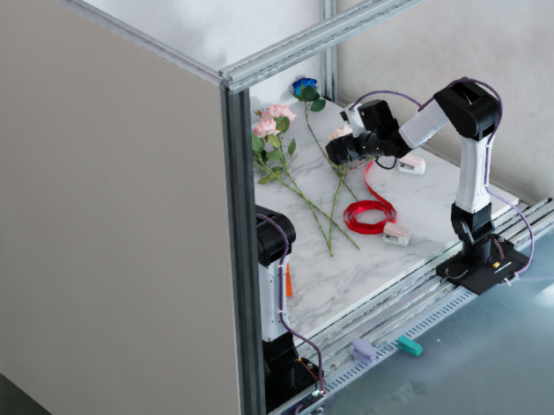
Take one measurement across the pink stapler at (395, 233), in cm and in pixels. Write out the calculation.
Real size: about 6.1 cm
Endpoints: (383, 231), (409, 236)
Size in the image = sqrt((409 - 383)^2 + (236 - 231)^2) = 26 px
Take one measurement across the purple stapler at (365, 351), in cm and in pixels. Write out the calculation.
Real size: about 5.3 cm
Endpoints: (353, 346), (376, 357)
Size in the image = sqrt((376 - 353)^2 + (357 - 346)^2) = 25 px
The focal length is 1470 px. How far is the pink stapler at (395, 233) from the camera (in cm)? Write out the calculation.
Depth = focal length * real size / size in the image = 1470 * 6.1 / 26 = 344.9 cm
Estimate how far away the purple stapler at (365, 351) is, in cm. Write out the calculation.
Depth = focal length * real size / size in the image = 1470 * 5.3 / 25 = 311.6 cm
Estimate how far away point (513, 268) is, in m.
3.29
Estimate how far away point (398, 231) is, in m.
3.35
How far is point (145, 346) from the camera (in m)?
2.60
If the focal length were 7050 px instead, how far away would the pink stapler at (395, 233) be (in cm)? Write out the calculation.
Depth = focal length * real size / size in the image = 7050 * 6.1 / 26 = 1654.0 cm
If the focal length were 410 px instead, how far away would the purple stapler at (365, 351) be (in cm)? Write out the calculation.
Depth = focal length * real size / size in the image = 410 * 5.3 / 25 = 86.9 cm
